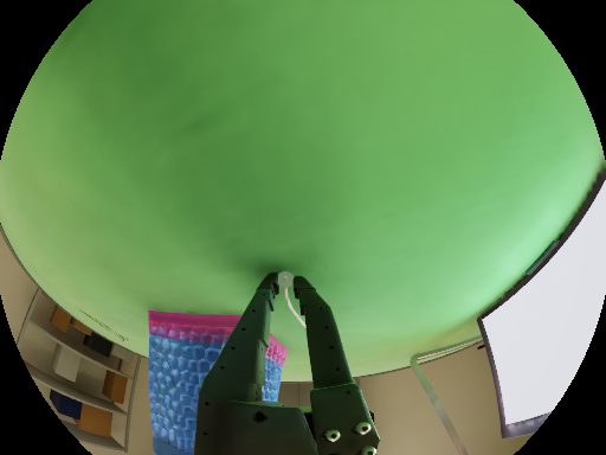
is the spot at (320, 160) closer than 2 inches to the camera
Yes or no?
no
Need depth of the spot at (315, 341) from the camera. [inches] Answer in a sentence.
The spot at (315, 341) is at a depth of 3.2 inches.
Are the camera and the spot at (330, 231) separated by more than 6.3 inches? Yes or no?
no
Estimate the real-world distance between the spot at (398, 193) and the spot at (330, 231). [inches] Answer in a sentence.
The Euclidean distance from the spot at (398, 193) to the spot at (330, 231) measures 1.3 inches.
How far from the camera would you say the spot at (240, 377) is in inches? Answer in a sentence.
Measured from the camera, the spot at (240, 377) is 2.6 inches away.
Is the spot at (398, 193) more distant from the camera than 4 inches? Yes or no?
no
